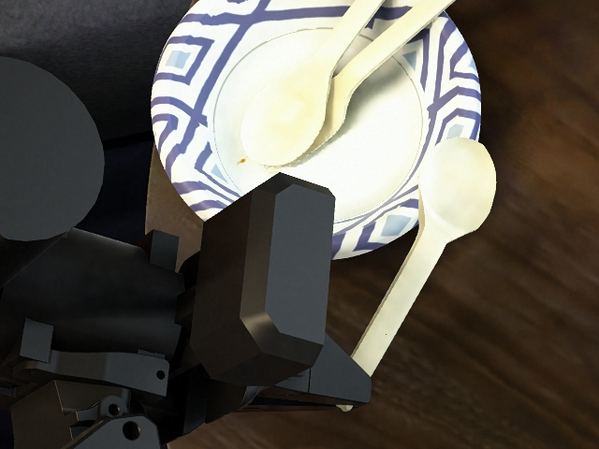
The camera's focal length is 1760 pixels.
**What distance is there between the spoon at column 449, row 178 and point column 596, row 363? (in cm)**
~12.9 cm

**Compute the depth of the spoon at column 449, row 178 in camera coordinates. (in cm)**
~73.6 cm

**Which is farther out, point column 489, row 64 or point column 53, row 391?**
point column 489, row 64

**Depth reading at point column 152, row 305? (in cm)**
~59.2 cm

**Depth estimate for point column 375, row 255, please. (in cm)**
~82.5 cm

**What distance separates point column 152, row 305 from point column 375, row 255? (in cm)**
~24.8 cm

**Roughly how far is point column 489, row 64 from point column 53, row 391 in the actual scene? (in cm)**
~35.2 cm

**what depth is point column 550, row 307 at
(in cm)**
~81.3 cm

